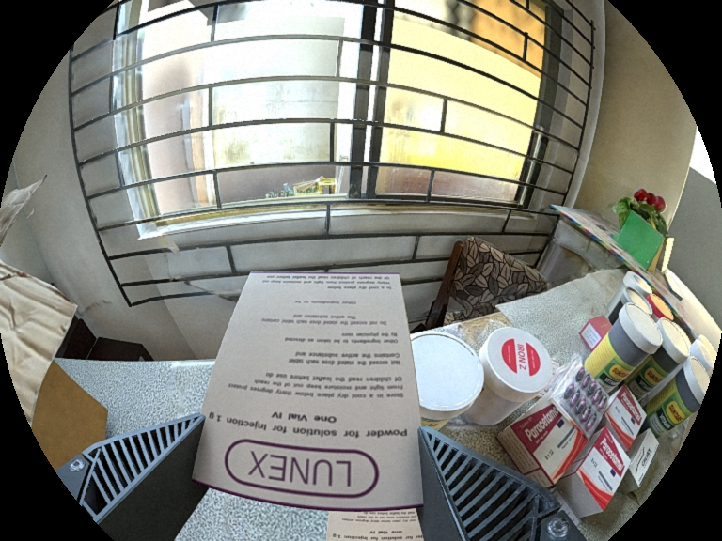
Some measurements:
How far does the camera sit from the capsule blister pack at (x=575, y=397)? -> 7.7 inches.
How far does the camera sit from the spot at pixel (x=388, y=381)? -> 3.1 inches.
How far does the camera sit from the spot at pixel (x=368, y=412)? -> 2.8 inches.
How far does the camera sit from the red white box at (x=537, y=458)? -> 6.2 inches.
How far does the camera sit from the medicine box at (x=290, y=426)? -> 2.6 inches.
How far does the camera sit from the spot at pixel (x=544, y=429)? -> 7.2 inches.
